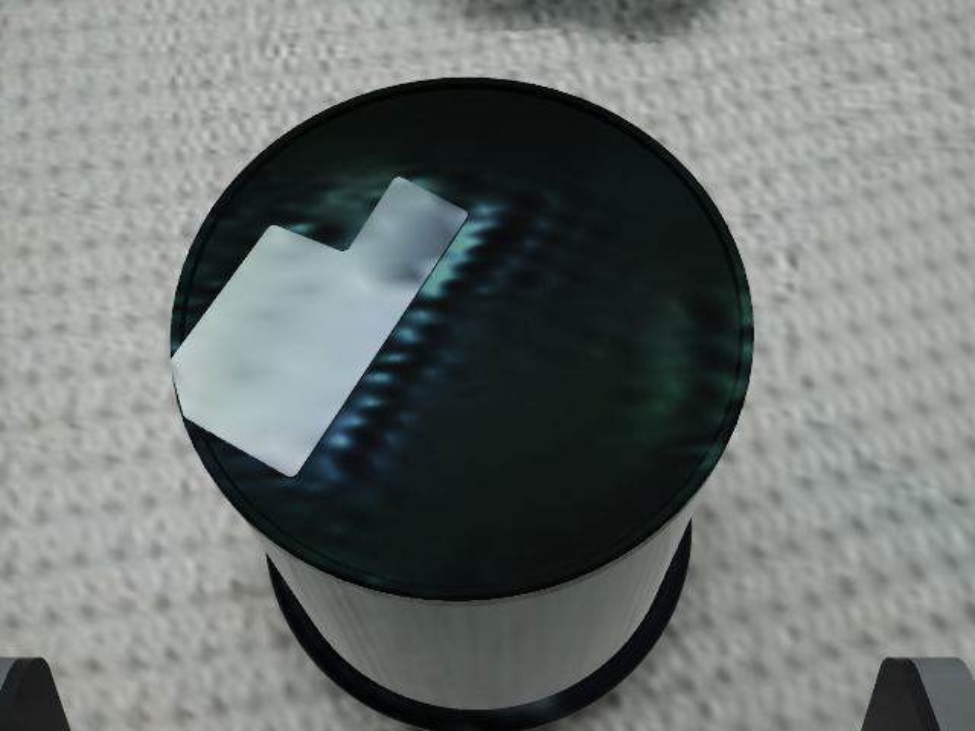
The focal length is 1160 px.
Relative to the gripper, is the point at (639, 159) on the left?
no
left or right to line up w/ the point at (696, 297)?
right
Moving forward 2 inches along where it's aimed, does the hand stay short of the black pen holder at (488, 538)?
no
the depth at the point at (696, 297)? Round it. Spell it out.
six inches
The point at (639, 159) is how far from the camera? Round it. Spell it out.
seven inches
